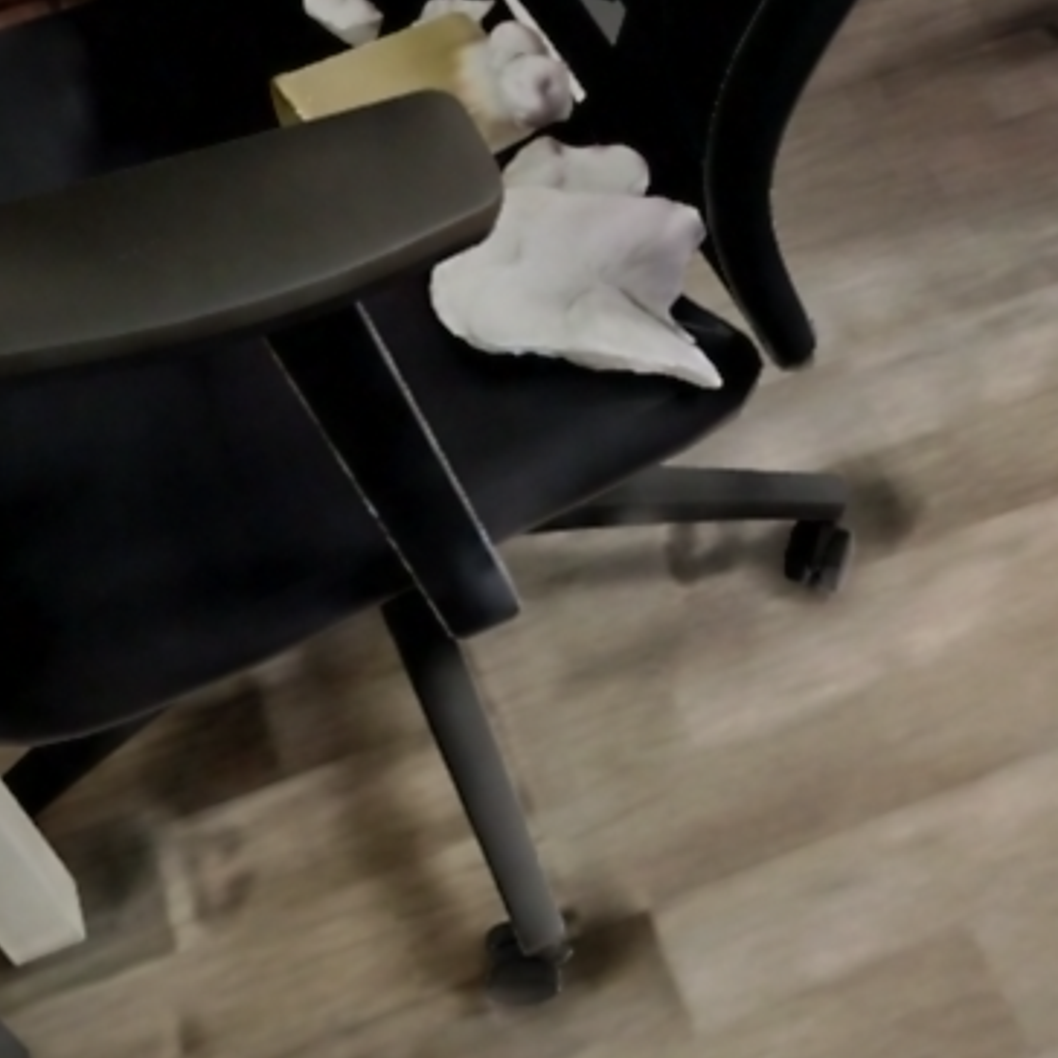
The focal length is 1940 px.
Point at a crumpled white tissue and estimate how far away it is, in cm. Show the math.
Position in the image: (524, 79)
Endpoints: (508, 23), (549, 124)
Span in the image = sqrt((549 - 508)^2 + (124 - 23)^2) = 109 px
Actual span ≈ 6.7 cm
Depth = focal length * actual span / span in the image = 1940 * 6.7 / 109 = 119.2 cm
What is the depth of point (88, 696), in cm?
101.2
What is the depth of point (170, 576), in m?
1.034
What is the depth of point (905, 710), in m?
1.464
